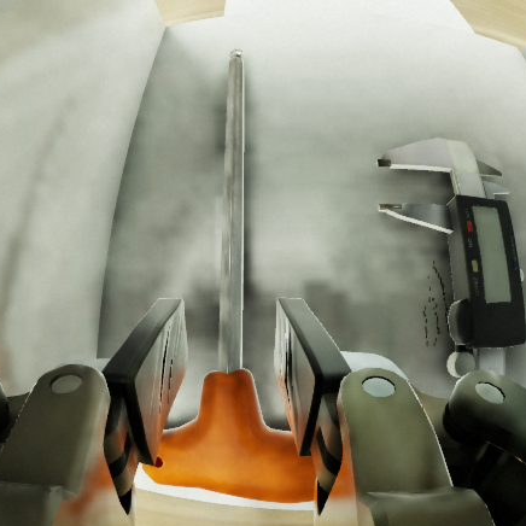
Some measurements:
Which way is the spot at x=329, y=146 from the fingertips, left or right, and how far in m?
0.05 m to the right

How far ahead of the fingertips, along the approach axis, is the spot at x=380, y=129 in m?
about 0.07 m

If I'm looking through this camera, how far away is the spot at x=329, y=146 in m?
about 0.13 m

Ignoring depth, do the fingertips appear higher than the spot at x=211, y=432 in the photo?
yes

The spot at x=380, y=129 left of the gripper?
no

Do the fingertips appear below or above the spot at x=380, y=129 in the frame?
below

